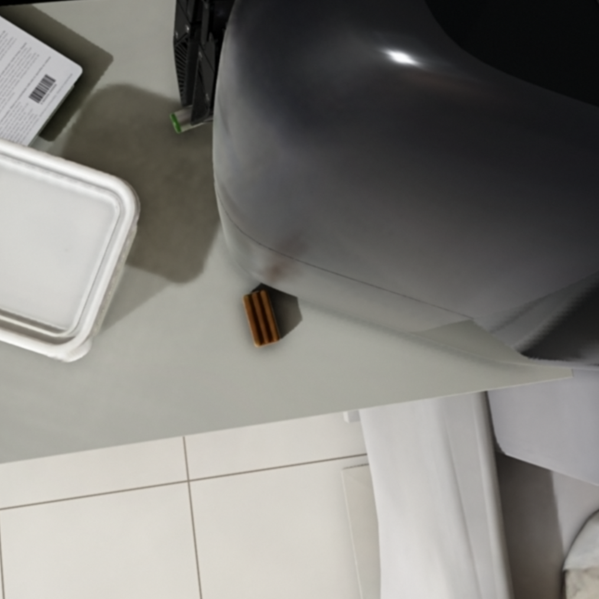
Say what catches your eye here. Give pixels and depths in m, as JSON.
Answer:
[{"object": "small brown ribbed block", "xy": [261, 326], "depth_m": 0.425}]

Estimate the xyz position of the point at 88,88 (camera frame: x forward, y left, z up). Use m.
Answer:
(0.450, 0.162, 0.162)

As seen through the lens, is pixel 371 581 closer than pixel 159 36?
No

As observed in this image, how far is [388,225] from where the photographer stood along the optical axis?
0.698 ft

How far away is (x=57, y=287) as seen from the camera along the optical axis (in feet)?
1.251

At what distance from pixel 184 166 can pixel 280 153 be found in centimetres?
27.5

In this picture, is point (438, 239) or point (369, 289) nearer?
point (438, 239)

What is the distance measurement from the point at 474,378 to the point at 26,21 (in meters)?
0.441

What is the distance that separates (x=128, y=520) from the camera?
1399mm

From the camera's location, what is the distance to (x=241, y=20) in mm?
178

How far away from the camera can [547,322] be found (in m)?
0.270

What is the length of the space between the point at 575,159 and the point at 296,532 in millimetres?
1411

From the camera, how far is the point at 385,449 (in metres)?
1.164

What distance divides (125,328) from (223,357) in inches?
2.94

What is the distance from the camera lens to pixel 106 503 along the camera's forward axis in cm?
140.0

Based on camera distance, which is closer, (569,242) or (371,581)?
(569,242)

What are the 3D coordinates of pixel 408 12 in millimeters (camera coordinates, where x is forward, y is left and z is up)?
(138, -26, 68)

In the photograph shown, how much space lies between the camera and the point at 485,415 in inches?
34.64
